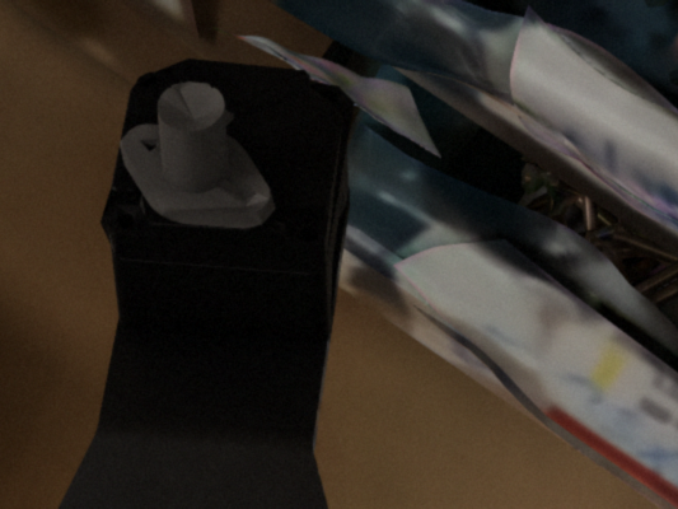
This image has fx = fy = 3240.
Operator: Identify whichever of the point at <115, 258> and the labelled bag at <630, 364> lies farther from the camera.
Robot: the labelled bag at <630, 364>
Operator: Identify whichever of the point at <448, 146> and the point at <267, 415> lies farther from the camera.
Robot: the point at <448, 146>
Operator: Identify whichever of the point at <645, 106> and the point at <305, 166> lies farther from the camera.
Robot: the point at <645, 106>
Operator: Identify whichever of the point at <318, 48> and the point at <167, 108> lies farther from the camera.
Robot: the point at <318, 48>
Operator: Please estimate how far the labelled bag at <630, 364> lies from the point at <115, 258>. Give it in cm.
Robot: 21.2 cm
